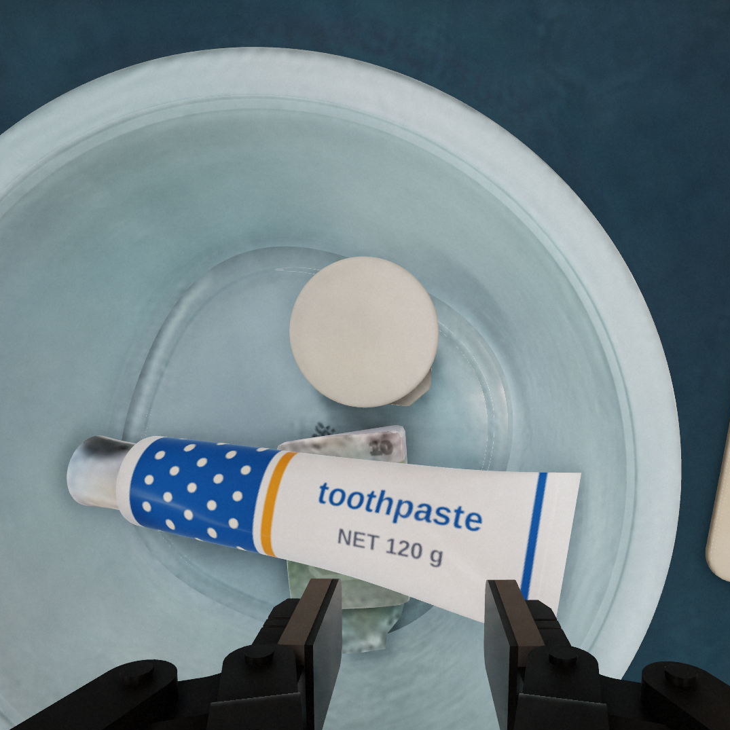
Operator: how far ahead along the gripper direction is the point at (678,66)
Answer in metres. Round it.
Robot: 0.14 m
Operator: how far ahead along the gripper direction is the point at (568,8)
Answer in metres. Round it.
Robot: 0.15 m
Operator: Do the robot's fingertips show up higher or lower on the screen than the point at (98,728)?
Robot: higher
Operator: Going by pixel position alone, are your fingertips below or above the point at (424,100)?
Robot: below
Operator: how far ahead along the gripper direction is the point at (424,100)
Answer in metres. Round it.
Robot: 0.05 m
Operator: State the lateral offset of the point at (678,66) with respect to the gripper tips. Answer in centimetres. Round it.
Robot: 11 cm right
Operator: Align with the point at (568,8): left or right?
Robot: right
